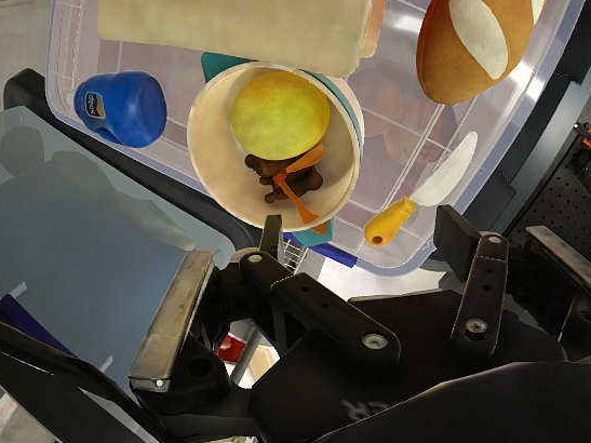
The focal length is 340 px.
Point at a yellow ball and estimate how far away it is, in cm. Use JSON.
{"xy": [270, 130], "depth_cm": 20.9}
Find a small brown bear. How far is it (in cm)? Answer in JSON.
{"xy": [291, 183], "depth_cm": 26.9}
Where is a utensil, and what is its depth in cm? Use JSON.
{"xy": [445, 179], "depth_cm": 25.7}
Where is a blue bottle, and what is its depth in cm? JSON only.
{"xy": [117, 102], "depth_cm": 25.1}
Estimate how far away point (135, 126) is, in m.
0.261
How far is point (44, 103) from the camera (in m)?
0.414
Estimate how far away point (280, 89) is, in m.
0.208
